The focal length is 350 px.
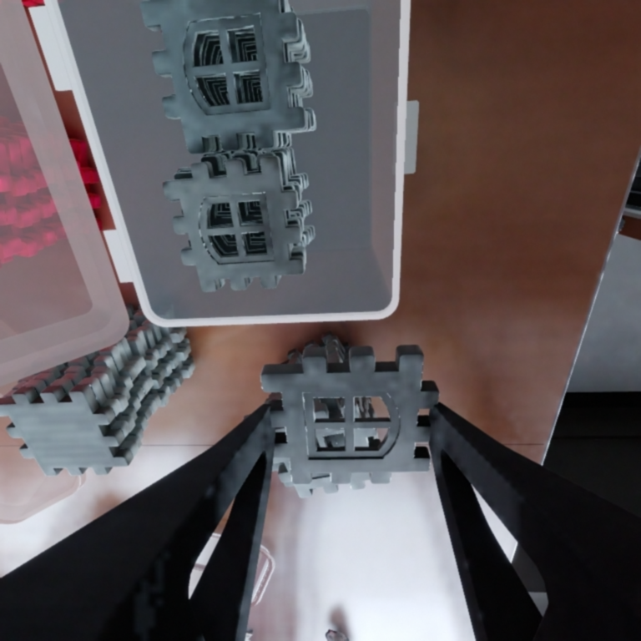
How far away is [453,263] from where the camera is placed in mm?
211

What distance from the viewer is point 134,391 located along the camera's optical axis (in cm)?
19.3

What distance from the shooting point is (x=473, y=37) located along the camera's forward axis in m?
0.163

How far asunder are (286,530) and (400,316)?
244mm

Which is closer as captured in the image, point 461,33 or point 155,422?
point 461,33

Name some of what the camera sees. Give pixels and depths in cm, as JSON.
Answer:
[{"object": "grey grid block", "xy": [358, 382], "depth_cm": 10.4}, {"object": "plain grey tile", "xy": [68, 426], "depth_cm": 16.6}]

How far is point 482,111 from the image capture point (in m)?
0.176

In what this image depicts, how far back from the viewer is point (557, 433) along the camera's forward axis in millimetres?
1070

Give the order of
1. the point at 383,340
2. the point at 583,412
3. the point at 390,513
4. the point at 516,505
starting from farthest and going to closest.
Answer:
1. the point at 583,412
2. the point at 390,513
3. the point at 383,340
4. the point at 516,505

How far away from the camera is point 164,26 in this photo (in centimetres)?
12.2

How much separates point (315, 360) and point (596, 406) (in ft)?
4.710

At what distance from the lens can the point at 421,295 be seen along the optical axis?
0.726 feet

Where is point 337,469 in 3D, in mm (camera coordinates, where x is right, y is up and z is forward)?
(6, -52, 120)

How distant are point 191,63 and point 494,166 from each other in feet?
0.502

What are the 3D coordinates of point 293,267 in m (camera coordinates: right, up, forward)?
(-0.012, 0.023, 0.153)

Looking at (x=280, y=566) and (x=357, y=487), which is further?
(x=280, y=566)

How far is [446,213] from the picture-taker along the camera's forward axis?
198mm

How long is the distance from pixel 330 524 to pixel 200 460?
0.987 ft
